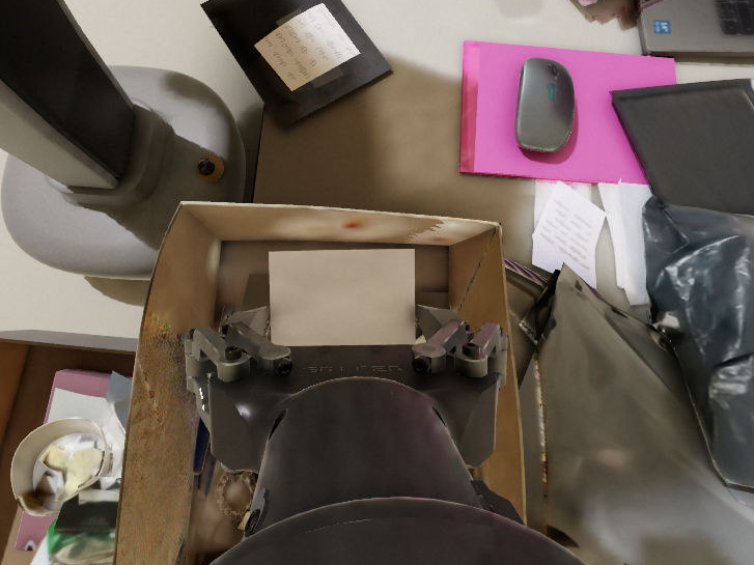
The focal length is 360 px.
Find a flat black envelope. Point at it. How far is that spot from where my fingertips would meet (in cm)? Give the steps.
Where the fingertips would meet: pixel (340, 308), depth ~ 23.3 cm
Flat black envelope: pixel (312, 55), depth ~ 38.3 cm
Forward = object depth - fingertip depth = 38.3 - 23.3 = 15.0 cm
Right of the fingertips ~ -2.6 cm
Down from the fingertips ~ -23.8 cm
Distance = sqrt(forward**2 + right**2 + down**2) = sqrt(15.0**2 + (-2.6)**2 + (-23.8)**2) = 28.3 cm
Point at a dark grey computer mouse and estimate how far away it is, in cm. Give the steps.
Location: (540, 126)
Opposite edges: (516, 102), (574, 107)
Apparent span = sqrt((574 - 516)**2 + (107 - 102)**2) = 58 px
True span ~ 5.6 cm
Distance from the camera = focal length * true span / apparent span = 360 * 5.6 / 58 = 34.8 cm
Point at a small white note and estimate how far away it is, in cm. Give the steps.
Location: (574, 227)
Opposite edges: (534, 231), (598, 236)
Apparent span = sqrt((598 - 534)**2 + (236 - 231)**2) = 64 px
True span ~ 6.4 cm
Distance from the camera = focal length * true span / apparent span = 360 * 6.4 / 64 = 36.0 cm
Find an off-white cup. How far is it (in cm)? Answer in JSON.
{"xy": [36, 476], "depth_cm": 45.8}
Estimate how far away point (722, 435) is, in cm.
25.2
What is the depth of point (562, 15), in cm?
41.4
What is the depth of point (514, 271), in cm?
34.5
